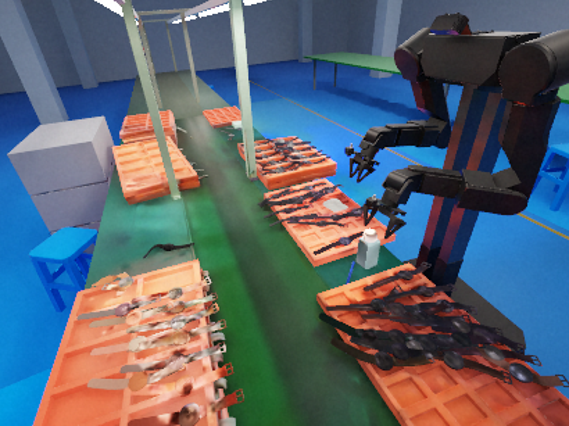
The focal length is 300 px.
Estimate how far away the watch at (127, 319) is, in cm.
77.2
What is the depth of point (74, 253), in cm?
166.1
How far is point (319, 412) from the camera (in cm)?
66.1
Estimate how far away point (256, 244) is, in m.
1.17
